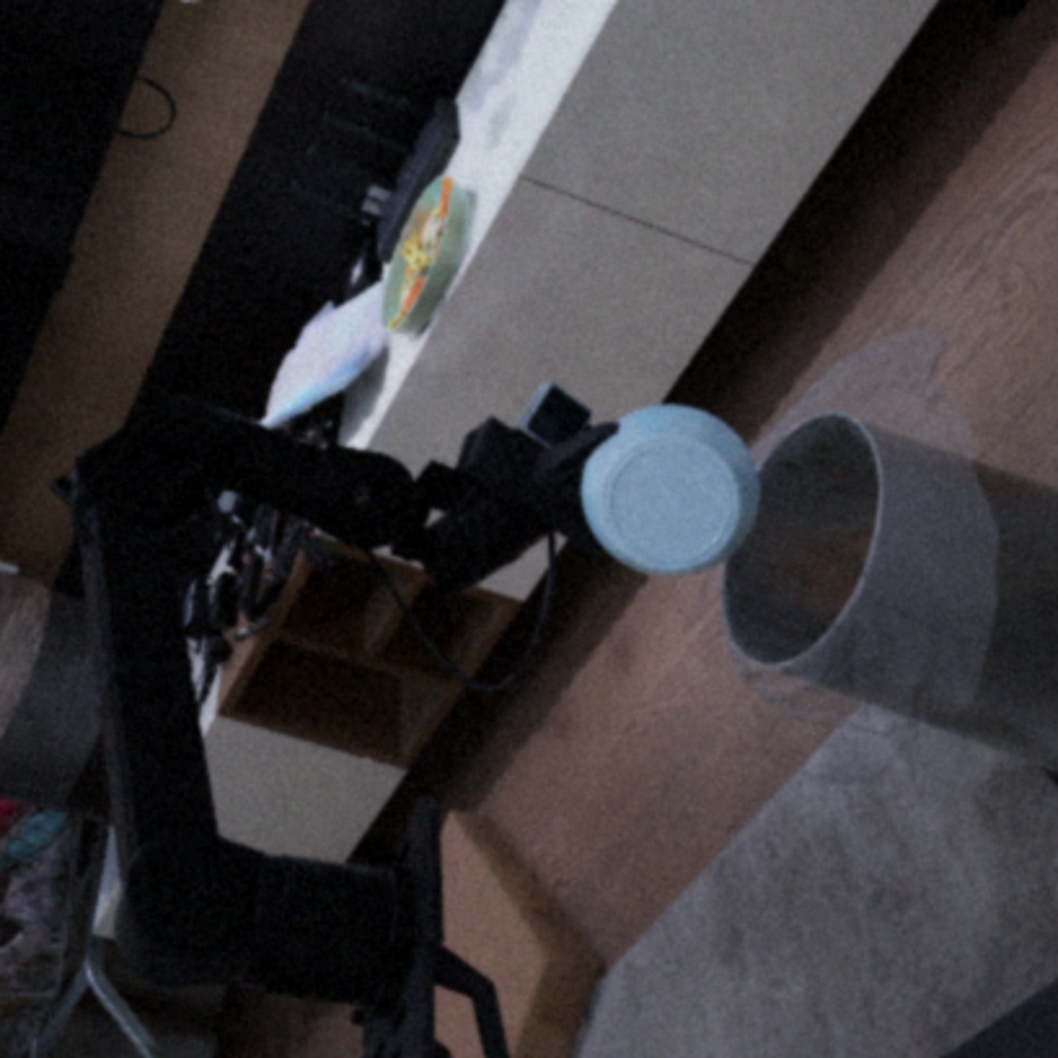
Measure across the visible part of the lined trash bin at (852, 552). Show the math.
Actual size ≈ 24.9 cm
Opposite edges: (809, 389), (900, 729)
Size in the image = √((900 − 809)² + (729 − 389)²) = 352 px
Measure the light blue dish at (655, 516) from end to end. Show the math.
Actual size ≈ 11.5 cm
Opposite edges: (618, 559), (726, 424)
Size in the image = √((726 − 618)² + (559 − 424)²) = 173 px
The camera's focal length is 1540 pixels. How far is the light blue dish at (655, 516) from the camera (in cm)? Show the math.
Depth = focal length × actual size / size in the image = 1540 × 11.5 / 173 = 102.4 cm
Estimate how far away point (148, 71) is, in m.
2.01
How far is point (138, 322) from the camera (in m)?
2.26
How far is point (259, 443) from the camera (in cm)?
113.4
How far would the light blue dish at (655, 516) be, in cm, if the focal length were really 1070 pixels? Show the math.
Depth = focal length × actual size / size in the image = 1070 × 11.5 / 173 = 71.1 cm
